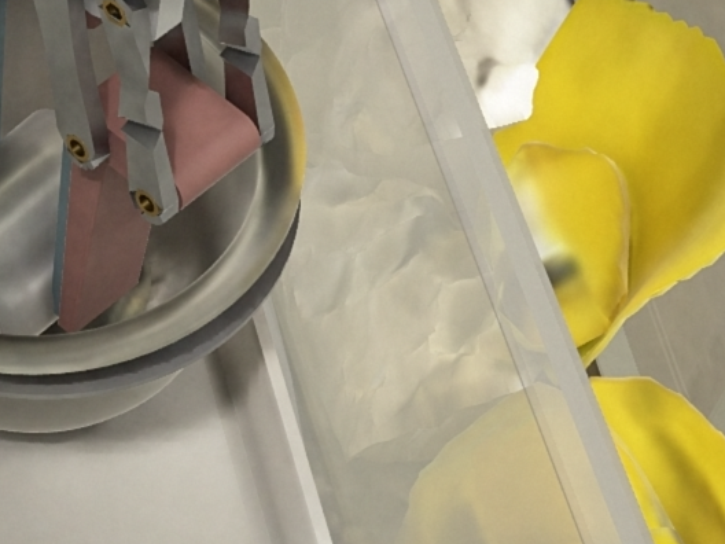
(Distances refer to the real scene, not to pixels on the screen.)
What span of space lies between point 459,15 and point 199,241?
11.7 centimetres

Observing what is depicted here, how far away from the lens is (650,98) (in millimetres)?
656

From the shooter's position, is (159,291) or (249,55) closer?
(249,55)

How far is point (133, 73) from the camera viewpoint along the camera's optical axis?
49.9 centimetres

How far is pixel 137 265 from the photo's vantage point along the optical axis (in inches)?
23.06

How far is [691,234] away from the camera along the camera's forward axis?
2.060 ft

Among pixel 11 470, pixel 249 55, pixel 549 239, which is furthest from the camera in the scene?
pixel 549 239

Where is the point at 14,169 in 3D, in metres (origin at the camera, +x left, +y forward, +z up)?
(0.073, 0.580, 0.022)

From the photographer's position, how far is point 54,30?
50.7cm

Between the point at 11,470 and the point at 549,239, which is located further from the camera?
the point at 549,239

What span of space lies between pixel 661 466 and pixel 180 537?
108 mm

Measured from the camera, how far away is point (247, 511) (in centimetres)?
59.8

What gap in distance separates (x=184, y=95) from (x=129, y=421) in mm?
104

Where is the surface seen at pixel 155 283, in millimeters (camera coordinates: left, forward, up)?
(46, 613, -3)

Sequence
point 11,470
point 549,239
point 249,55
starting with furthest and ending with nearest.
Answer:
point 549,239 > point 11,470 > point 249,55

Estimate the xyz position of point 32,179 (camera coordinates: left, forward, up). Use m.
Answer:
(0.070, 0.578, 0.019)

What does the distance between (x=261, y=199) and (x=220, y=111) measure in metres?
0.04

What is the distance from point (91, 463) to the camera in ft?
1.97

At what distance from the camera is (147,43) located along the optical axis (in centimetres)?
49.3

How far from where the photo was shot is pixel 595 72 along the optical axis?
0.68 meters

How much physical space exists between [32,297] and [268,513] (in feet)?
0.23
